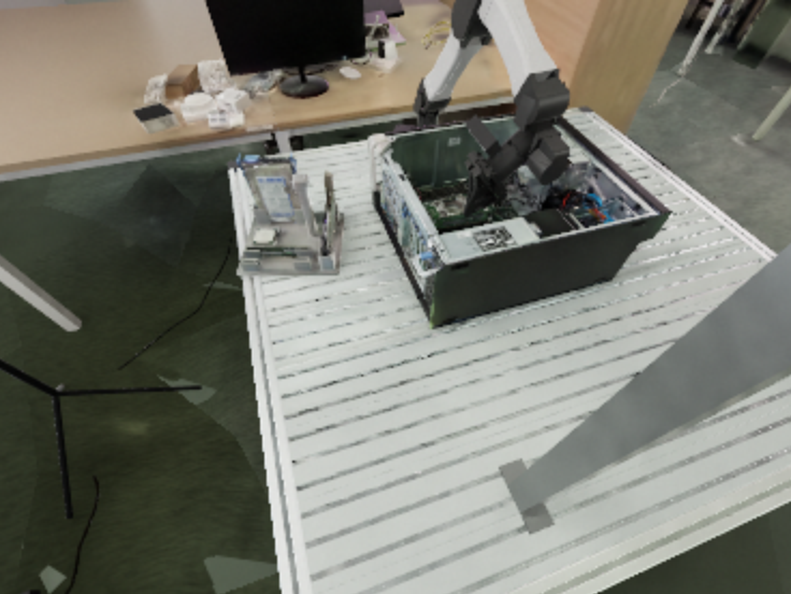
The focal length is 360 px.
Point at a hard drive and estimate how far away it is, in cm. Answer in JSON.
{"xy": [278, 181], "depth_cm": 77.5}
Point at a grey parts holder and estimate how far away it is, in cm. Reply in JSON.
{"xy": [293, 231], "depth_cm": 84.9}
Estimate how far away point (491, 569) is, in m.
0.490
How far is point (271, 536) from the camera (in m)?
1.234
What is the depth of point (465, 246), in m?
0.596
